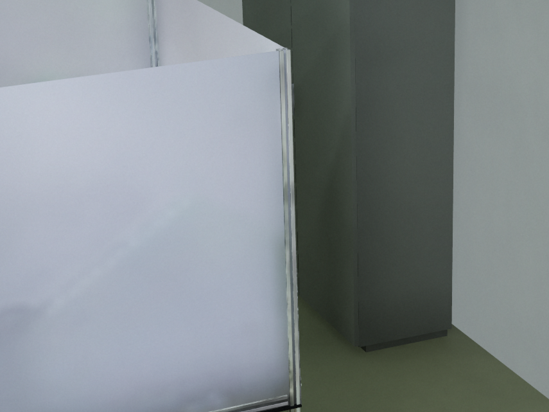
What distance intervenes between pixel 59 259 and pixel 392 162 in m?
2.330

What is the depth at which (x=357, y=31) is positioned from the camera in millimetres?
5474

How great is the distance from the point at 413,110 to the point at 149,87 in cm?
225.8

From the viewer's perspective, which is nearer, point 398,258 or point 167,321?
point 167,321

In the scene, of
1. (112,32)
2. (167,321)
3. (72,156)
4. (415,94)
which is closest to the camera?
(72,156)

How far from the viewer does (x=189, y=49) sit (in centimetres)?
449.6

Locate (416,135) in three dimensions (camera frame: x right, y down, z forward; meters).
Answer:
(0.565, -0.281, 5.709)

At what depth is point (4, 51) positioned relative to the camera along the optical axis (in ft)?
15.306

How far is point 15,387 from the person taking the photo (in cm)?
369.0

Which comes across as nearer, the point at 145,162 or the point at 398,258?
the point at 145,162

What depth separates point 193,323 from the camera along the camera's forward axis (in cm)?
382.8

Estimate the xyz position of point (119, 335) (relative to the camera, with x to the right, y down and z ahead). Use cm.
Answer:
(-40.8, 34.1, 375.6)

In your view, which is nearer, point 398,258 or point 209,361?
point 209,361

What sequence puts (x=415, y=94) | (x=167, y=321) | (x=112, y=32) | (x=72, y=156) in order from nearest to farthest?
1. (x=72, y=156)
2. (x=167, y=321)
3. (x=112, y=32)
4. (x=415, y=94)

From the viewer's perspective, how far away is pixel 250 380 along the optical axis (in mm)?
3948

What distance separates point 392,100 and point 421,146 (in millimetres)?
245

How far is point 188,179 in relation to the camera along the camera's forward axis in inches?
145.54

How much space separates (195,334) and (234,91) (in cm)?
66.8

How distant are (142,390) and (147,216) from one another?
48.9 centimetres

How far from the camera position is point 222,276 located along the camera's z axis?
3.818 m

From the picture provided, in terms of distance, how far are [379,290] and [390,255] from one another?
0.155 m

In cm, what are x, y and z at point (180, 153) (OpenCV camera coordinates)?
(-24.2, -13.3, 366.6)

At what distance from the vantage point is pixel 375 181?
5.703 m
